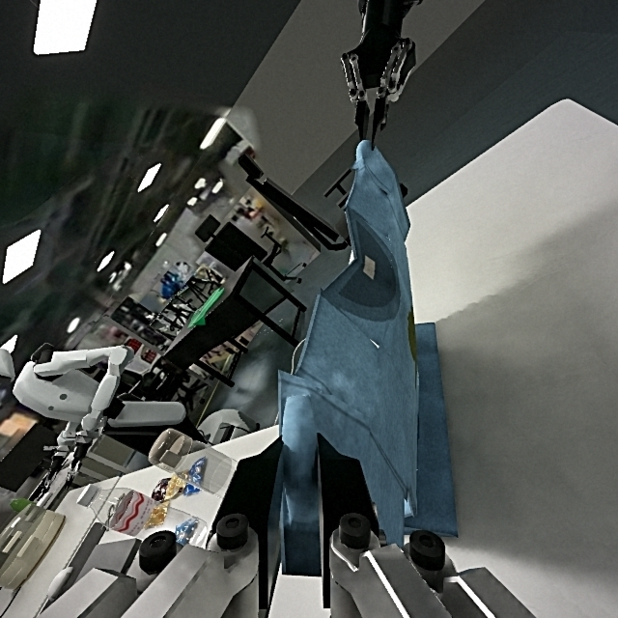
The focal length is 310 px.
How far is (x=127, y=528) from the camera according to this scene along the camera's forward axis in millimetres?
518

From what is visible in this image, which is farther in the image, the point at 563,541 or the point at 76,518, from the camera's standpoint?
the point at 76,518

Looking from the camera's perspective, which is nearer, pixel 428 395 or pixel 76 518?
pixel 428 395

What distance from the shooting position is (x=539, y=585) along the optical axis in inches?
9.31

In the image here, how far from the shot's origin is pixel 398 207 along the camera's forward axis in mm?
425

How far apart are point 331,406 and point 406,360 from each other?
0.492 feet

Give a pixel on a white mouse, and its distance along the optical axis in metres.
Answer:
(59,583), 0.950 metres

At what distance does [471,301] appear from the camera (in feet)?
1.549

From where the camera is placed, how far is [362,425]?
159 millimetres

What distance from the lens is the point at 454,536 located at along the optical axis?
0.294 metres

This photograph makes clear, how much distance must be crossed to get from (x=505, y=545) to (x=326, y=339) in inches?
10.06

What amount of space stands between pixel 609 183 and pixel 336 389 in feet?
1.724

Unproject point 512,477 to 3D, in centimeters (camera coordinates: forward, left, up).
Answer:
(29.3, -19.5, -16.2)

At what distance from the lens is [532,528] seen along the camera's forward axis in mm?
260

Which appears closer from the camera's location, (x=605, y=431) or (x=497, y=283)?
(x=605, y=431)

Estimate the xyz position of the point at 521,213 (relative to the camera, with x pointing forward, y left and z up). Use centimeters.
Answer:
(51.5, -35.9, 16.0)

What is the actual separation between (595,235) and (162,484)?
1.090m

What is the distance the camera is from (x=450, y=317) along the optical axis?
48.4 centimetres
